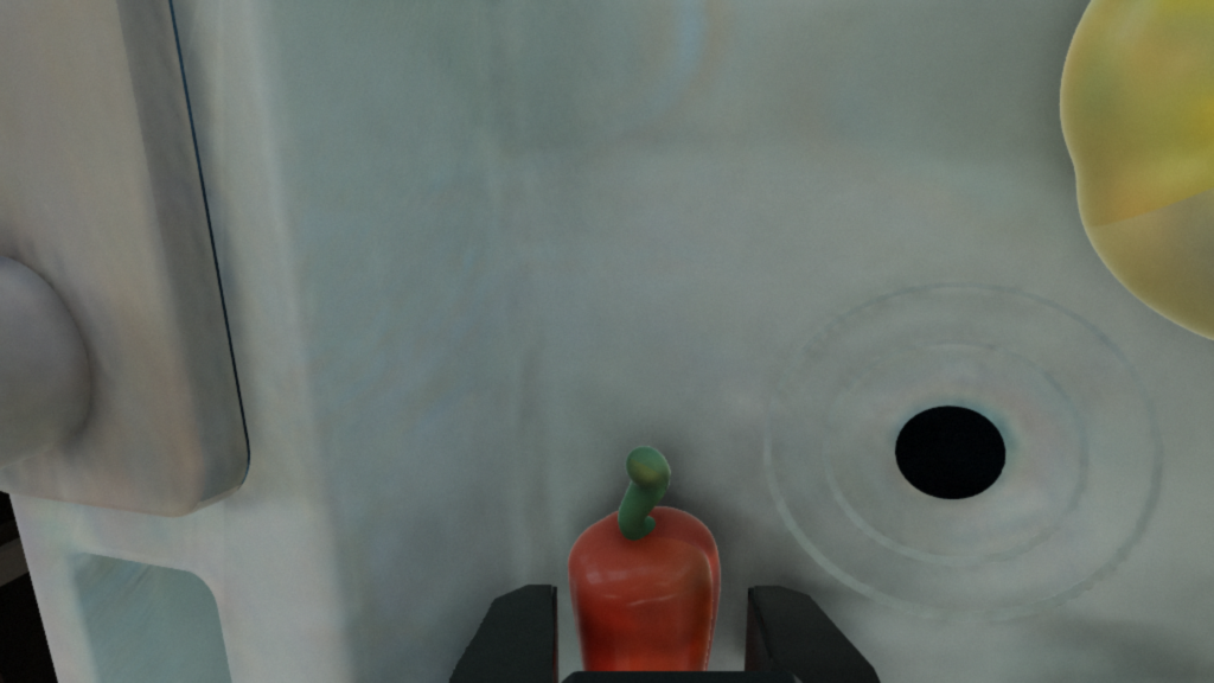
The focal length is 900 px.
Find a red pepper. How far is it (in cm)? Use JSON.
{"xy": [641, 597], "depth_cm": 15.1}
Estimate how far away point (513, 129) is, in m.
0.166
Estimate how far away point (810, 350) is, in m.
0.159
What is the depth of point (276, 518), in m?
0.134
